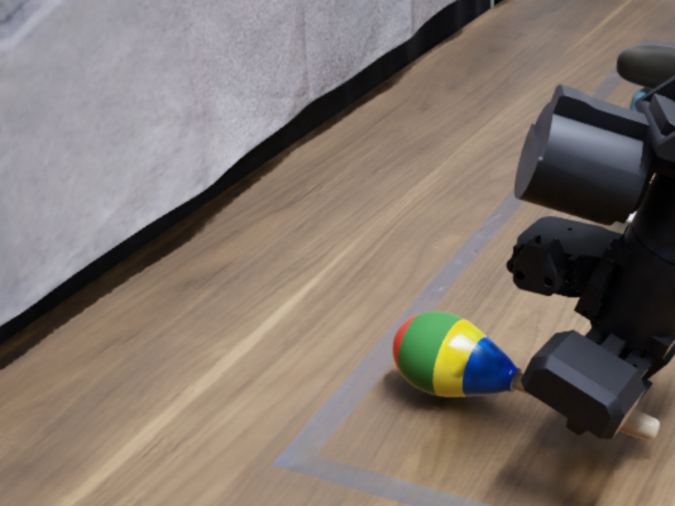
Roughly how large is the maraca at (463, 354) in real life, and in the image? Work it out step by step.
Physical span ≈ 7.8 cm
Edges: (393, 354), (506, 354)
Span in the image = 506 − 393 = 113 px
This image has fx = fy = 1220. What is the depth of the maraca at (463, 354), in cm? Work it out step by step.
Depth = focal length × physical span ÷ span in the image = 1220 × 7.8 ÷ 113 = 84.2 cm
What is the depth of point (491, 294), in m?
0.99
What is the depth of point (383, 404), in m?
0.85
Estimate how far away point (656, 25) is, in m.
1.71
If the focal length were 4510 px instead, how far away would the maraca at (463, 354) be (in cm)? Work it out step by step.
Depth = focal length × physical span ÷ span in the image = 4510 × 7.8 ÷ 113 = 311.3 cm
